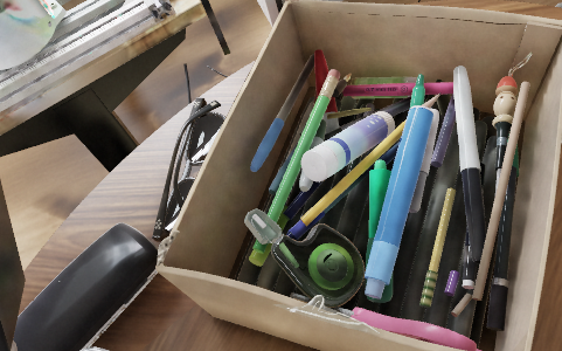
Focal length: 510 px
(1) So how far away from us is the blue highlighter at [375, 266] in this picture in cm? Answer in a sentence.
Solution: The blue highlighter at [375, 266] appears at a camera distance of 31.4 cm.
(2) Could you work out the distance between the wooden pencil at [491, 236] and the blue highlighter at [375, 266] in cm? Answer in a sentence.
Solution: Measured in 3D, the distance from the wooden pencil at [491, 236] to the blue highlighter at [375, 266] is 7.2 cm.
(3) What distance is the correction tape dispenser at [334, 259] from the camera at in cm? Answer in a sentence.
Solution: From the lens, the correction tape dispenser at [334, 259] is about 32.9 cm away.
